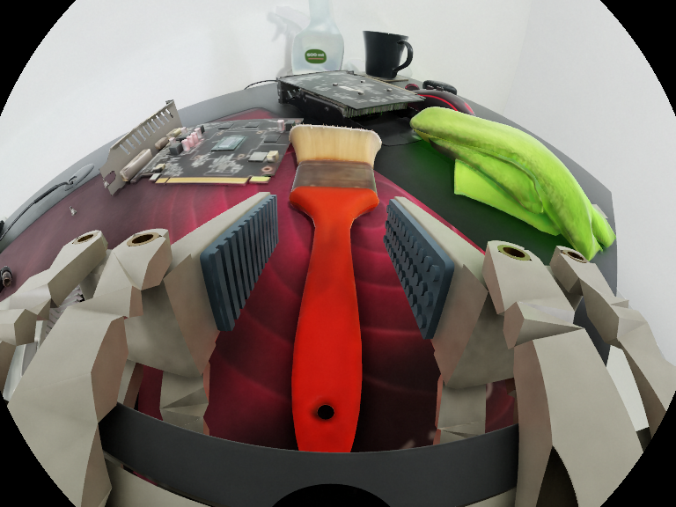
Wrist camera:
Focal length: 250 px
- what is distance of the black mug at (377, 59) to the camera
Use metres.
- 0.389 meters
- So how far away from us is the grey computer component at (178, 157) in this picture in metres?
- 0.182 meters
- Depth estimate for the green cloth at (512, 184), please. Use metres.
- 0.154 meters
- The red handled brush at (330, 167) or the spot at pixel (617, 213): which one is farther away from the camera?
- the spot at pixel (617, 213)
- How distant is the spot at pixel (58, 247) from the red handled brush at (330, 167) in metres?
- 0.237 meters
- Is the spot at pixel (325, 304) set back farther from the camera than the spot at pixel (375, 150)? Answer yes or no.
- no
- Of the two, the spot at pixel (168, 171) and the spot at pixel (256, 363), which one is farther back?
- the spot at pixel (168, 171)
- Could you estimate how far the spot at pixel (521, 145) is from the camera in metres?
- 0.145 meters
